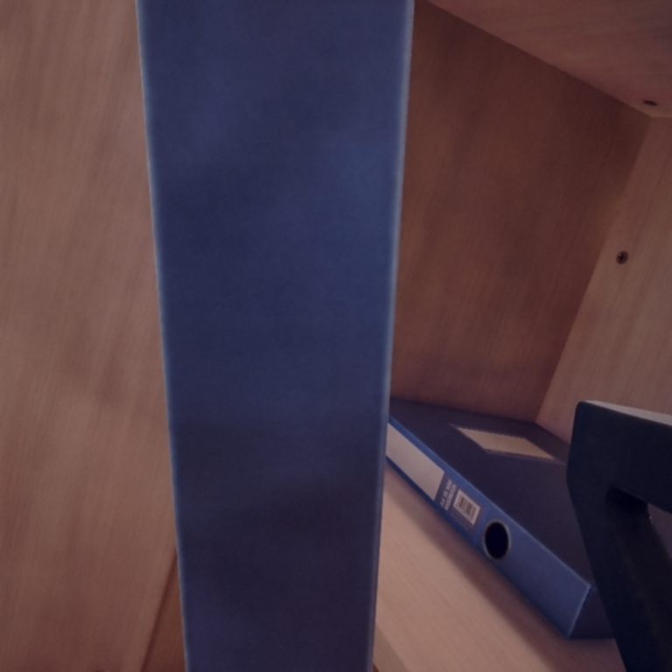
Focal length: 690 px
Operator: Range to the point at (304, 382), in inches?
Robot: roughly 4.1 inches
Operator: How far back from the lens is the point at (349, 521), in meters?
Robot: roughly 0.113 meters
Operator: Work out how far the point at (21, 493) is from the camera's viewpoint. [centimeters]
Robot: roughly 60.6 centimeters
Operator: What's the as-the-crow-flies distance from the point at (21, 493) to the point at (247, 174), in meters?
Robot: roughly 0.600 meters
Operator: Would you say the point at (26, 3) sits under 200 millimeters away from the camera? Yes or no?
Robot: no
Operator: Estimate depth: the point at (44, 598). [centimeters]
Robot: roughly 63.2 centimeters
